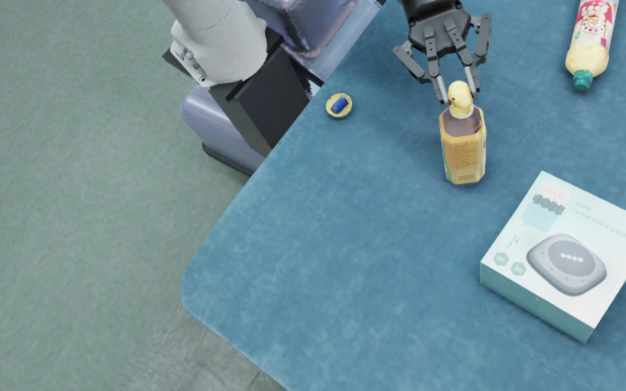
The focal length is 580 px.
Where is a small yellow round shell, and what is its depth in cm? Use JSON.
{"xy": [328, 107], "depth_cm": 104.3}
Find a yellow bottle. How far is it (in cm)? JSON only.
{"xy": [600, 19], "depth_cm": 91.3}
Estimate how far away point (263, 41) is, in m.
1.134
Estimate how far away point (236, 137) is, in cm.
153.6
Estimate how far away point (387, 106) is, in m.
1.024
